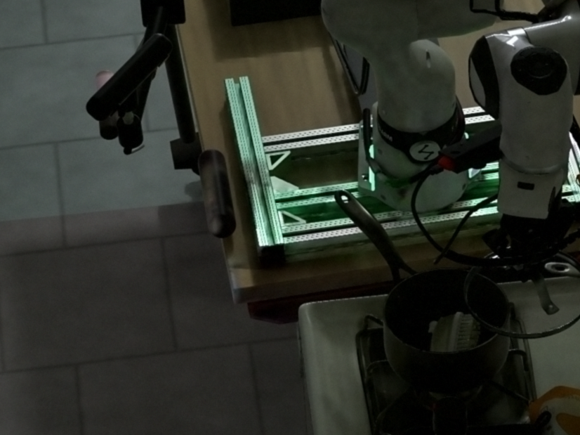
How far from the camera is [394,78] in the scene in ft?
14.265

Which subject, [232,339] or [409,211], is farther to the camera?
[232,339]

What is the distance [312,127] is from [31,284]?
1028 millimetres

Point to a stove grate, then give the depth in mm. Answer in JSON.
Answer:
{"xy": [378, 421], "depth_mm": 3962}

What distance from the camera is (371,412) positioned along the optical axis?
401.4 centimetres

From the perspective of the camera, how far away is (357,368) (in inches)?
160.75

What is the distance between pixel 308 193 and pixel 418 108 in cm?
26.1

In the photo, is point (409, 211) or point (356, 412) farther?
point (409, 211)

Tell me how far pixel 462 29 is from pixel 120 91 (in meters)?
0.581

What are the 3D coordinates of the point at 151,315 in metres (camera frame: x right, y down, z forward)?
(-0.248, 0.175, 5.503)

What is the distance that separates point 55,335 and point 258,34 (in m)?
0.851

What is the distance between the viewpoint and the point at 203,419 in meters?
5.299

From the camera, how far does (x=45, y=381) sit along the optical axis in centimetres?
539.0

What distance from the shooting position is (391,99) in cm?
438.5

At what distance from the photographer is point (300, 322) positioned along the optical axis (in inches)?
163.10

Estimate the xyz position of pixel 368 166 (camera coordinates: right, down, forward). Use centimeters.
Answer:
(11.7, -7.6, 456.1)

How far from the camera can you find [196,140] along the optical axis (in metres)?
5.646

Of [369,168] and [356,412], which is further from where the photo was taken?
[369,168]
